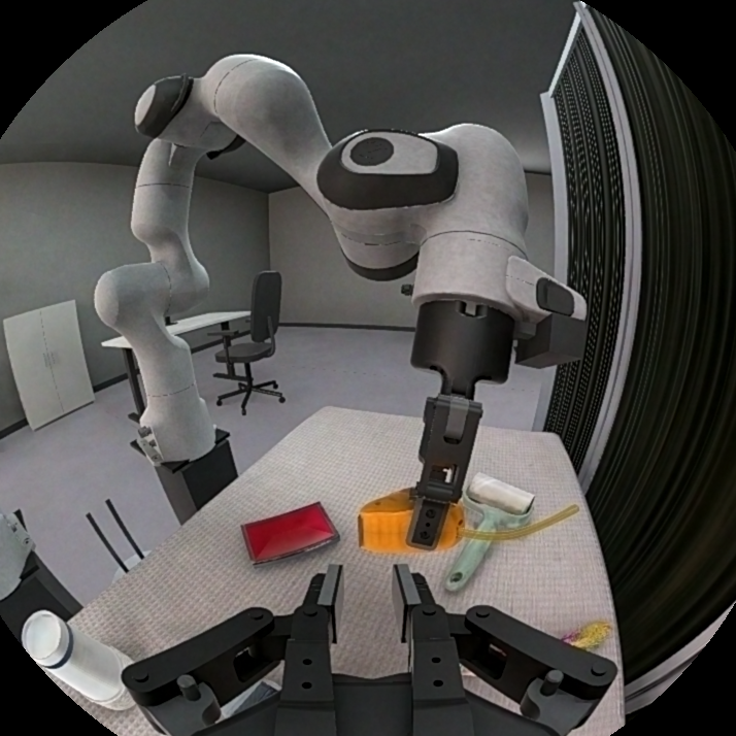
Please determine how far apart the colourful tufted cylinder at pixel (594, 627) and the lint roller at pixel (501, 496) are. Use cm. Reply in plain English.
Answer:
The segment joining the colourful tufted cylinder at pixel (594, 627) and the lint roller at pixel (501, 496) has a length of 23.3 cm.
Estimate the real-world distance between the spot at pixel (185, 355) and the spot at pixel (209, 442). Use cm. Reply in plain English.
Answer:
The 3D distance between the spot at pixel (185, 355) and the spot at pixel (209, 442) comes to 19.0 cm.
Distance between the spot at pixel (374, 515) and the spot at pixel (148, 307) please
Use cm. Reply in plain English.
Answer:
The straight-line distance between the spot at pixel (374, 515) and the spot at pixel (148, 307) is 47.3 cm.
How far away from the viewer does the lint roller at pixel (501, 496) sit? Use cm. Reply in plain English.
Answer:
From the lens, the lint roller at pixel (501, 496) is about 37.3 cm away.
